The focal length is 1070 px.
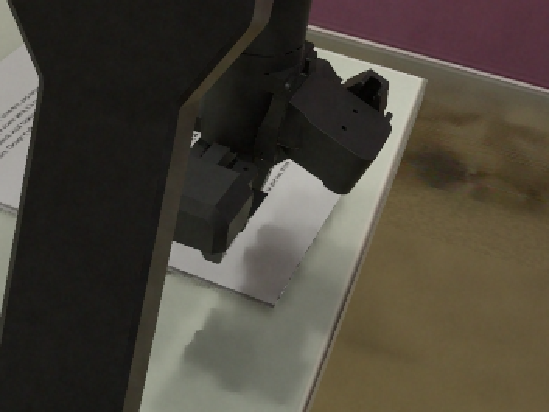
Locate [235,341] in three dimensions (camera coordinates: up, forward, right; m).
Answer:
(-0.083, 0.668, -0.024)

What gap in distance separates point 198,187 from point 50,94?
274 mm

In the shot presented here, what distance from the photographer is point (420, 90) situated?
0.935 m

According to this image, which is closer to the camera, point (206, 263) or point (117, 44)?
point (117, 44)

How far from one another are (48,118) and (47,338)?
0.061 m

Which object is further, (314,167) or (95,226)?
(314,167)

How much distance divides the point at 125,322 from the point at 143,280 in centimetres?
1.3

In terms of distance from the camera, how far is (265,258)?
723 mm

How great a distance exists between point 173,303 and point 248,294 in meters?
0.048

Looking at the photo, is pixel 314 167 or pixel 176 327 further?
pixel 176 327

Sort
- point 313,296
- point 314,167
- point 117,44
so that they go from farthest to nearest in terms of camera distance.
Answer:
point 313,296, point 314,167, point 117,44

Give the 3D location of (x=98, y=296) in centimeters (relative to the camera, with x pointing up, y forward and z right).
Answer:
(-2.5, 30.1, -4.8)

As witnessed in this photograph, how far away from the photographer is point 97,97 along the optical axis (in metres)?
0.290

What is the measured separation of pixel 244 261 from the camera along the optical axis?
0.718 metres

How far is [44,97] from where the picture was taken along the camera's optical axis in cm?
29.2

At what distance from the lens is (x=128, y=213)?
29.6 centimetres

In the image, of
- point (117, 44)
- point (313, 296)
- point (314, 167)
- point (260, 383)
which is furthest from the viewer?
point (313, 296)

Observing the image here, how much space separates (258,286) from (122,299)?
40.2 centimetres

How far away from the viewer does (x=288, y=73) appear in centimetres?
57.9

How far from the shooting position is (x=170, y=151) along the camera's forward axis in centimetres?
29.3

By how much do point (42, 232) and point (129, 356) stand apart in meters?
0.042

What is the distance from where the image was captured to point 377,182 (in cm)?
81.8

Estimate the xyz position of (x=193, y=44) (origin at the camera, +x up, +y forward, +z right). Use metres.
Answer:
(0.042, 0.281, -0.021)
